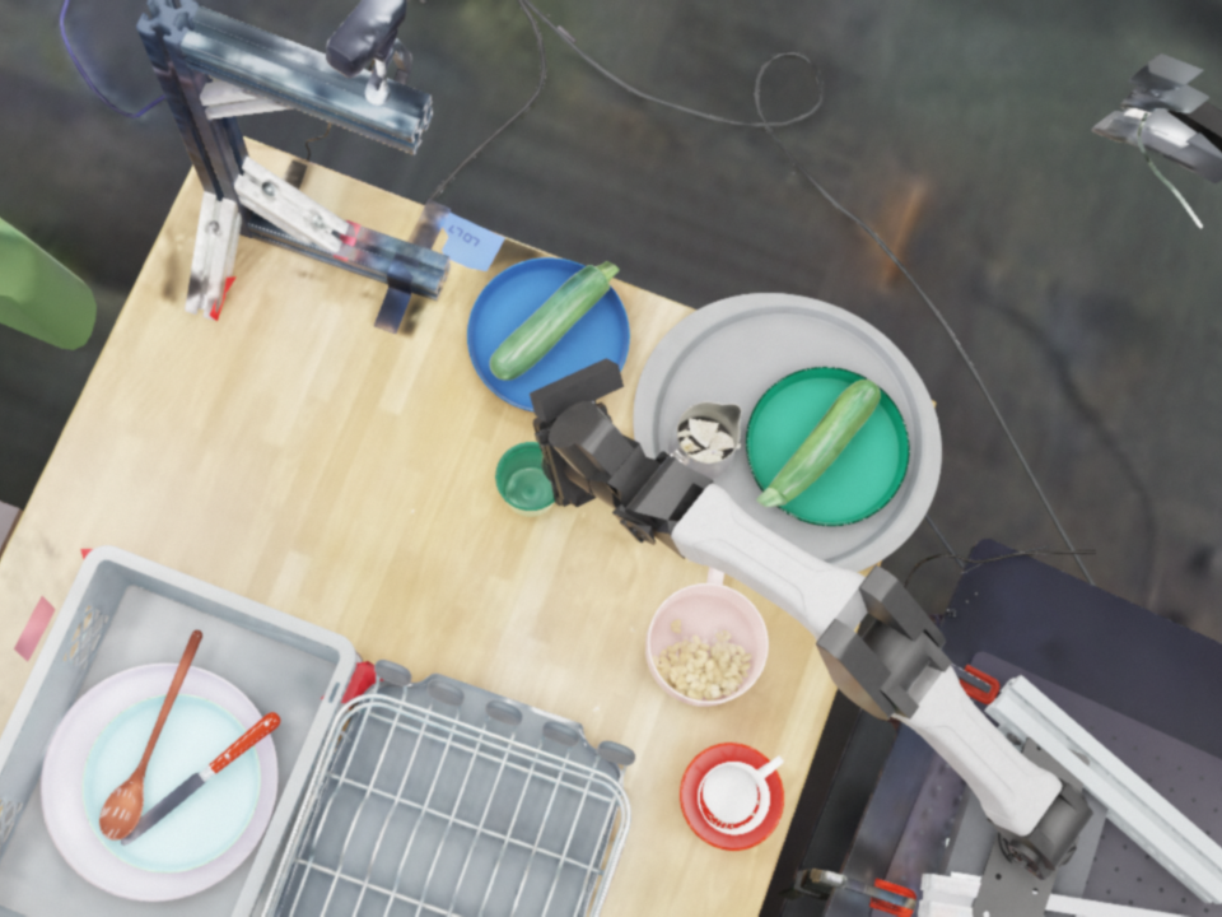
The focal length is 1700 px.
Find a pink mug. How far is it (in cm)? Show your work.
Pixel: (728, 611)
Endpoints: (657, 681), (756, 607)
Size in pixels = √((756 - 657)² + (681 - 607)²) = 124 px
Actual size ≈ 13.1 cm
Depth = focal length × actual size / size in pixels = 1700 × 13.1 / 124 = 179.6 cm
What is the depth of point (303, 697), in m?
1.831
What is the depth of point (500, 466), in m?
1.841
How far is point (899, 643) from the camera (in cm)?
151.9
